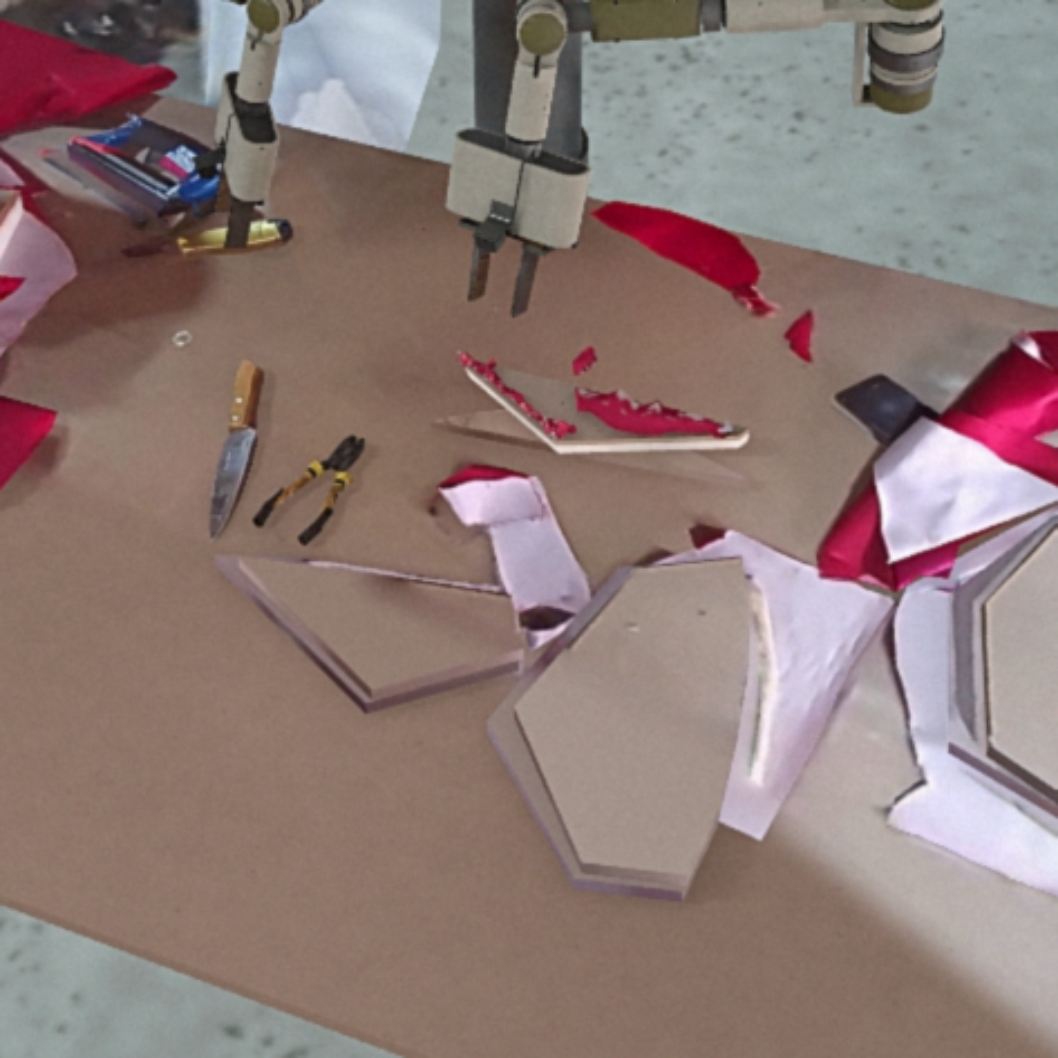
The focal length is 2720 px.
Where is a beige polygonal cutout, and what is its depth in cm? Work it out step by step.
Pixel: (654, 663)
Endpoints: (521, 698), (740, 725)
Size in the image = sqrt((740 - 521)^2 + (725 - 698)^2) = 221 px
True size ≈ 21.4 cm
Distance from the camera = focal length * true size / size in the image = 2720 * 21.4 / 221 = 263.4 cm
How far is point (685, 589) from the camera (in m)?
2.795
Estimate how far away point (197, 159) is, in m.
3.240
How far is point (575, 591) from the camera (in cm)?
284.7
